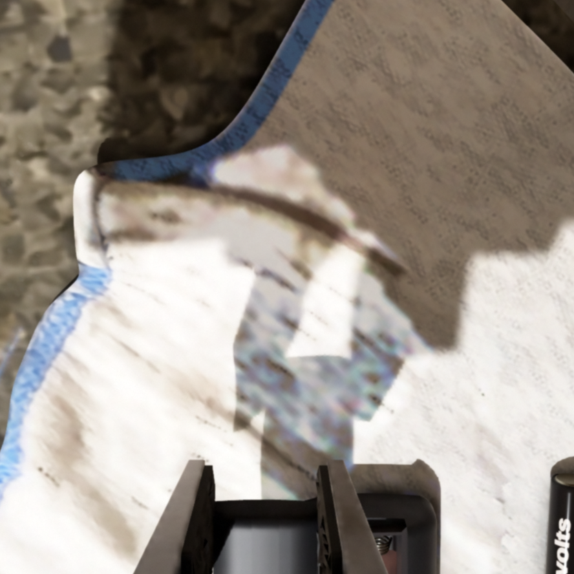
The estimated depth of the spot at pixel <460, 350> from the camera is 20.7 cm.
The camera sees the spot at pixel <360, 52> at a depth of 19.2 cm.
The spot at pixel <358, 388> appears at a camera distance of 21.0 cm.
Seen from the camera, the spot at pixel <68, 536> lies at a depth of 21.5 cm.
The spot at pixel <460, 350> and the spot at pixel <367, 85> are 7.7 cm apart.
Judging by eye, the spot at pixel <395, 270> is 20.2 cm from the camera.
The camera sees the spot at pixel <367, 85> at a depth of 19.3 cm.
